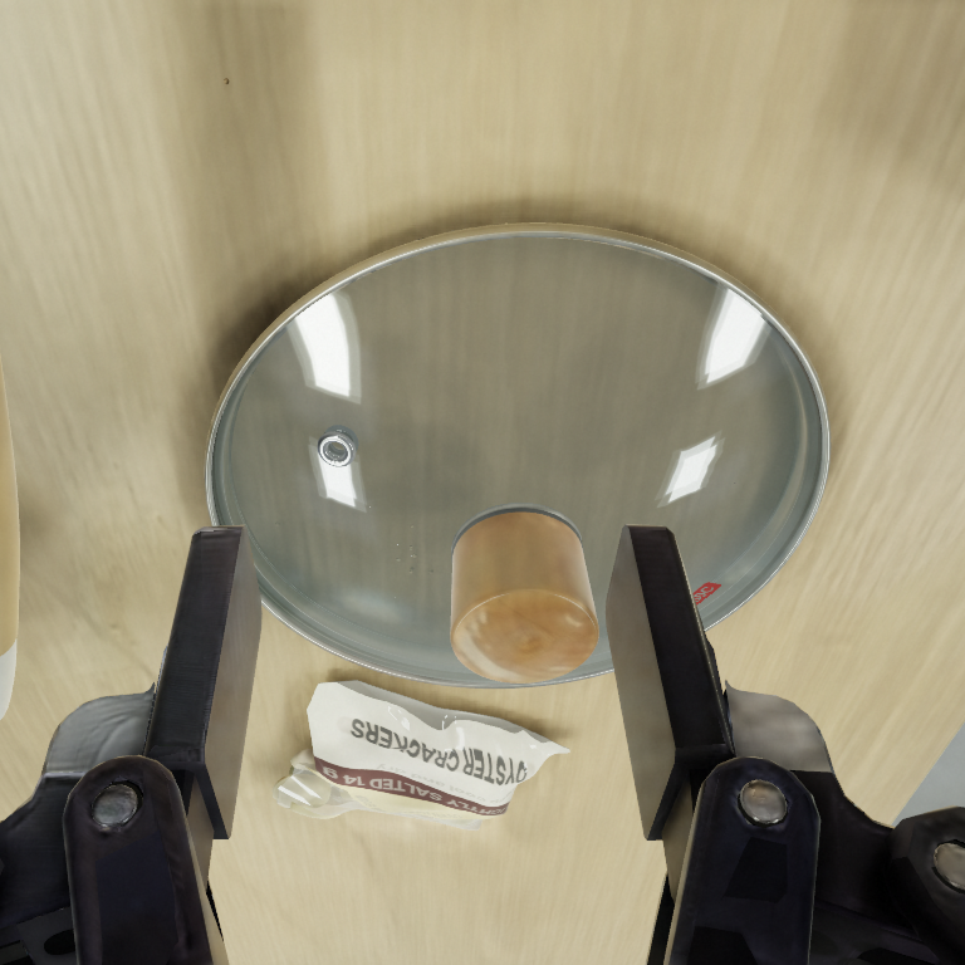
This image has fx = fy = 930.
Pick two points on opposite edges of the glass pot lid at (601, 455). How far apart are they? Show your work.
Real span ~ 16.3 cm
Edge pixels: (204, 455), (830, 455)
Apparent span = 830 - 204 = 626 px
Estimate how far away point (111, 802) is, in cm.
9.7
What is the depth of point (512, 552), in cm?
22.2
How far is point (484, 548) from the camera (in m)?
0.23
